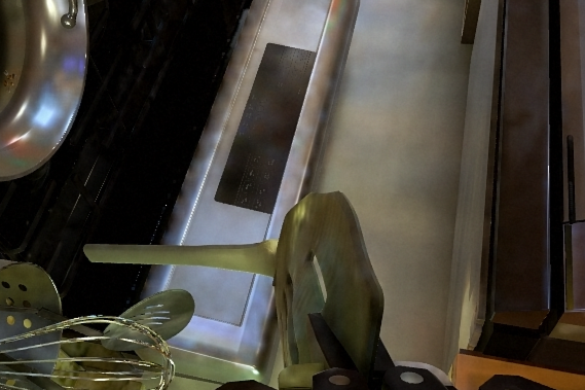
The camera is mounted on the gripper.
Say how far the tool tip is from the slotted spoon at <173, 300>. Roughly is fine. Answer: ~34 cm
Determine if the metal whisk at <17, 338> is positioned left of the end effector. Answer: yes
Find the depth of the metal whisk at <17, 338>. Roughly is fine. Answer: ~42 cm
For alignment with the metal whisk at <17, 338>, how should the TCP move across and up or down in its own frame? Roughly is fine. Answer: left: 18 cm, down: 11 cm
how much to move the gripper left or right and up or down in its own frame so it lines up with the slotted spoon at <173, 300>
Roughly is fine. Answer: left: 8 cm, down: 11 cm
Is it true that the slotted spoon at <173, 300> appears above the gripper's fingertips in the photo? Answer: yes
